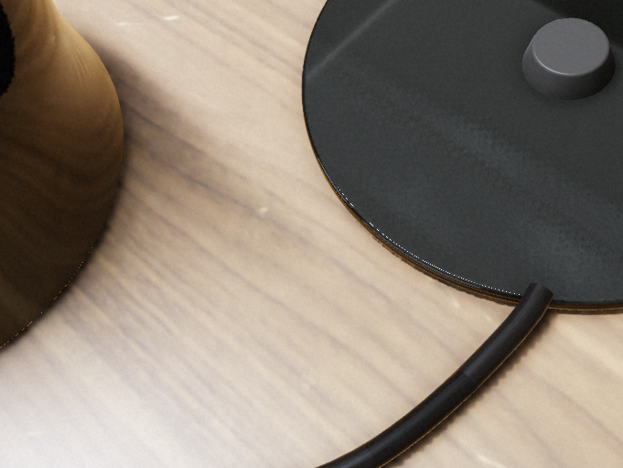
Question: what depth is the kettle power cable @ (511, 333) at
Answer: 32.0 cm.

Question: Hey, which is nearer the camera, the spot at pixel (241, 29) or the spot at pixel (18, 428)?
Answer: The spot at pixel (18, 428).

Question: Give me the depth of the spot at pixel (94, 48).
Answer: 40.7 cm.

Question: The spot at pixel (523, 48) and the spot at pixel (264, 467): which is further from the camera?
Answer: The spot at pixel (523, 48).

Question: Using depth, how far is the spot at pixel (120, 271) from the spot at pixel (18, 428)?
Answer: 5.9 cm.

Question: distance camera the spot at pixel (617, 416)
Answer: 31.3 cm.

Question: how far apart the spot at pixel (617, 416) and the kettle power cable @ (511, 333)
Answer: 3.6 cm.

